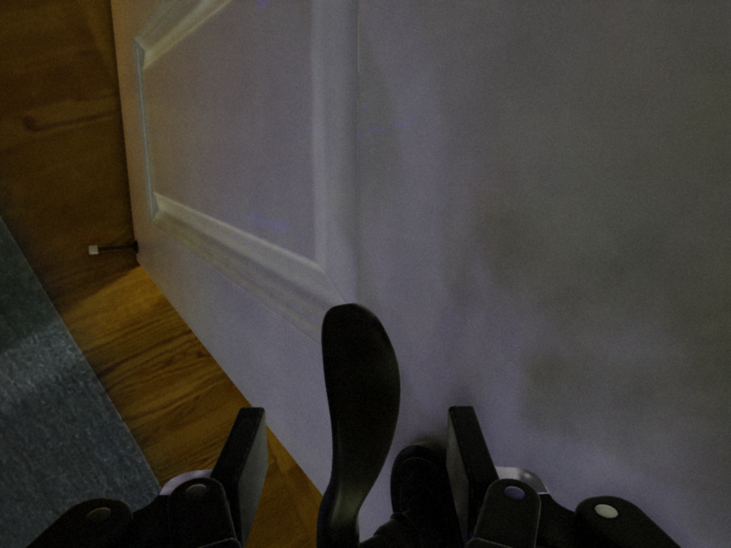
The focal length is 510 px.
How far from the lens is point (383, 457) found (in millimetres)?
161

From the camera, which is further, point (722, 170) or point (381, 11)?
point (381, 11)

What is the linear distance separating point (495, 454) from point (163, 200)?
61.8cm

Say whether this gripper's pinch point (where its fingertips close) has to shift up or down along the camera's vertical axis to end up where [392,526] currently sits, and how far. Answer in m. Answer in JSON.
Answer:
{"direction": "down", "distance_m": 0.046}

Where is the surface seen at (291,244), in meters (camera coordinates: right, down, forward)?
(-0.045, -0.018, 0.314)

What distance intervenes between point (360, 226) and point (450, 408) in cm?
11.0

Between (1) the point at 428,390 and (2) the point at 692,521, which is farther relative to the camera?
(1) the point at 428,390

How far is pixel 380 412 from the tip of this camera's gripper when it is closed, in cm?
1.6

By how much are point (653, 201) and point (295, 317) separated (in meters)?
0.240

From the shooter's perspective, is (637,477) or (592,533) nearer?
(592,533)

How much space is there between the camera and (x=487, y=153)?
16.5 cm

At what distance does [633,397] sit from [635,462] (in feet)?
0.057

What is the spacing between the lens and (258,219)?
36.0 cm

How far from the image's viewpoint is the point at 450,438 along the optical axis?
0.494 ft

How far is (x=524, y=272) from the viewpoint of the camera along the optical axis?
15.8 cm

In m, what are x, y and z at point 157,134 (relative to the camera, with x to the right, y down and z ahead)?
(-0.260, -0.174, 0.642)

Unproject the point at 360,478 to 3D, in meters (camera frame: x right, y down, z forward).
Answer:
(-0.001, 0.064, 0.161)

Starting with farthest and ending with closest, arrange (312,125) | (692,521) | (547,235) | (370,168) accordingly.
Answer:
(312,125) > (370,168) > (547,235) > (692,521)

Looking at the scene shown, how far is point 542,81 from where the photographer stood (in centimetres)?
14.4

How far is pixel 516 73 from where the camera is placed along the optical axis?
0.152 m

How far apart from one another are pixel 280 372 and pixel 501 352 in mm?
218

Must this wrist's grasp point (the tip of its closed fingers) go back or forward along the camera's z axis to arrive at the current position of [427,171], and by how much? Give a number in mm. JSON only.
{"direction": "forward", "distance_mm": 29}

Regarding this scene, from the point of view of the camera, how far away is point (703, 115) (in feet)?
0.362

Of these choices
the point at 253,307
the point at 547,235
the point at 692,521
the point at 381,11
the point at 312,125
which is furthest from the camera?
the point at 253,307

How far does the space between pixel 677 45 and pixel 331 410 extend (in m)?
0.124

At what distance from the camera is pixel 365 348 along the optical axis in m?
0.151

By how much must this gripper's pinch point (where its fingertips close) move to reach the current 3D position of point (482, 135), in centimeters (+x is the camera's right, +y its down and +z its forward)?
(4.1, -9.4, 0.2)
